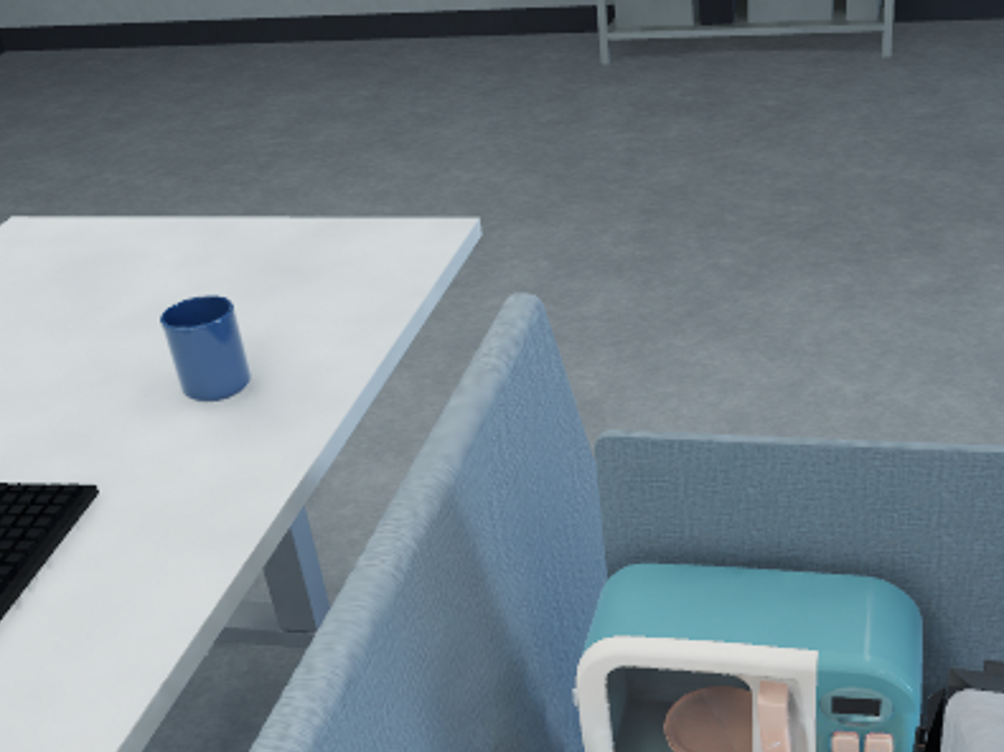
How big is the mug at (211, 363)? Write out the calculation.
True size ≈ 12.4 cm
Edge pixels: (192, 297), (222, 401)
Size in pixels = √((222 − 192)² + (401 − 297)²) = 108 px
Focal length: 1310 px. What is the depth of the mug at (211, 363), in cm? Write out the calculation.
Depth = focal length × true size ÷ size in pixels = 1310 × 12.4 ÷ 108 = 150.4 cm
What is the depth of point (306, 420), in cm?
140.5
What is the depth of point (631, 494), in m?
0.932
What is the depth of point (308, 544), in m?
2.136
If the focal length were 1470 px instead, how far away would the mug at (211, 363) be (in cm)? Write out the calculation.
Depth = focal length × true size ÷ size in pixels = 1470 × 12.4 ÷ 108 = 168.8 cm
